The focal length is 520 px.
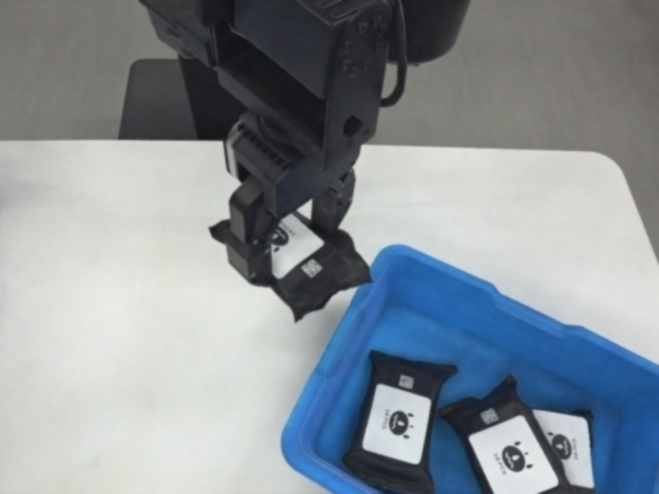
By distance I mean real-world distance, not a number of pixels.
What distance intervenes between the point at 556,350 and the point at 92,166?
0.58 m

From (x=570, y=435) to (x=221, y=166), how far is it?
49.1 cm

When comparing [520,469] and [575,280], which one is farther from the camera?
[575,280]

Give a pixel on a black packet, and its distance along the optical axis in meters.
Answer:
(297, 260), 0.442 meters

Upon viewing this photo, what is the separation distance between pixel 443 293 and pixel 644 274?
0.27m

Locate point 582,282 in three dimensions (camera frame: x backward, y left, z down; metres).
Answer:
(-0.618, -0.298, 0.042)

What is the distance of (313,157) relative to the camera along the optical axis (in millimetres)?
300

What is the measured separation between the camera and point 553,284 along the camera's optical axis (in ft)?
2.02

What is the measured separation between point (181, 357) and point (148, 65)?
1.10 meters

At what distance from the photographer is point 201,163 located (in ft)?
2.18

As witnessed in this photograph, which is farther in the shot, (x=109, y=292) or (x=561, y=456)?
(x=109, y=292)

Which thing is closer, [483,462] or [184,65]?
[483,462]

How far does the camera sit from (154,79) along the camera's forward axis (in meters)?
1.38

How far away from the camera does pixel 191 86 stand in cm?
108.3

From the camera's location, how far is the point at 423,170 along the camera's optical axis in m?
0.68

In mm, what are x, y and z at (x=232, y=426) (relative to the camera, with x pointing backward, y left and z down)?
(-513, 95, 175)

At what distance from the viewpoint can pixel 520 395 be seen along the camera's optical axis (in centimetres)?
54.4

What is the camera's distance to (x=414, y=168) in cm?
68.5
